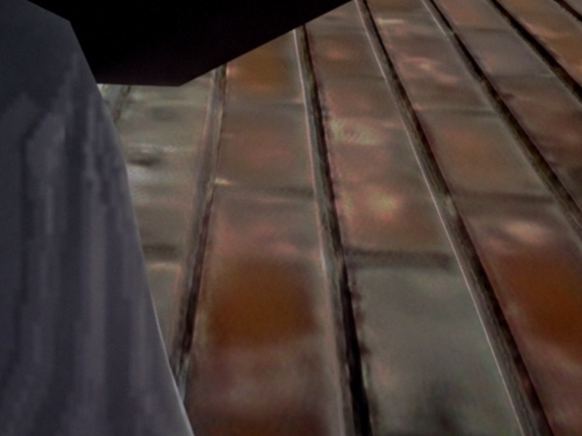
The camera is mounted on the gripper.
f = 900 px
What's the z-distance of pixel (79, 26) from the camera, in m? 0.154 m.
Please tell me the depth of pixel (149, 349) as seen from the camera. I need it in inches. 3.8 in.
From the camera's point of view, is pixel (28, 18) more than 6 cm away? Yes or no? Yes.
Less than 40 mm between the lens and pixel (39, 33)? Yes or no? No.
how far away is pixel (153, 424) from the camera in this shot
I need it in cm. 9.2 cm.
